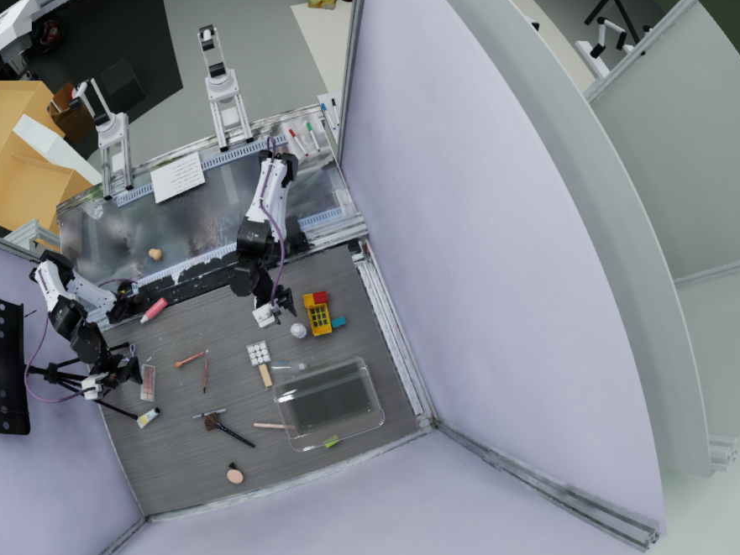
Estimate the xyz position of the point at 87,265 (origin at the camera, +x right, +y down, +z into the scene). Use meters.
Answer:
(-1.106, -0.040, 1.124)

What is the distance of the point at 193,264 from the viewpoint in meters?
1.184

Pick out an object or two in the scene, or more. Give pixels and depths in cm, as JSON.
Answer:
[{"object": "clear plastic organizer", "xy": [352, 401], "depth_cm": 86.1}, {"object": "black music stand", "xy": [6, 359], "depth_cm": 62.1}, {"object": "paper sheet", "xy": [165, 187], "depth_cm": 120.6}]

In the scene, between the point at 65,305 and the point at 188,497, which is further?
the point at 188,497

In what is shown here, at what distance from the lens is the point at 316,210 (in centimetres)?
127.7

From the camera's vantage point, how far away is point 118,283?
3.711 ft

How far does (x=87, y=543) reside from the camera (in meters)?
0.649

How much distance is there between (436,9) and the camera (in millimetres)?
414

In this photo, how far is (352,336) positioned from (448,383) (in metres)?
0.371

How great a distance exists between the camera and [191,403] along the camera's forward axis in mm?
1094

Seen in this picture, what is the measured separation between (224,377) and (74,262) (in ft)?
2.611

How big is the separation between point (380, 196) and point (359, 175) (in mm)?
188

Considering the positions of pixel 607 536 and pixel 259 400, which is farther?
pixel 259 400

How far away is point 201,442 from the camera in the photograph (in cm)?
107.1

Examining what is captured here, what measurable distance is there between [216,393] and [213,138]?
963 millimetres

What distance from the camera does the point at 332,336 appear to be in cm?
120.1

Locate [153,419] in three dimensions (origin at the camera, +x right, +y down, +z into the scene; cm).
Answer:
(-76.9, 50.1, 106.1)
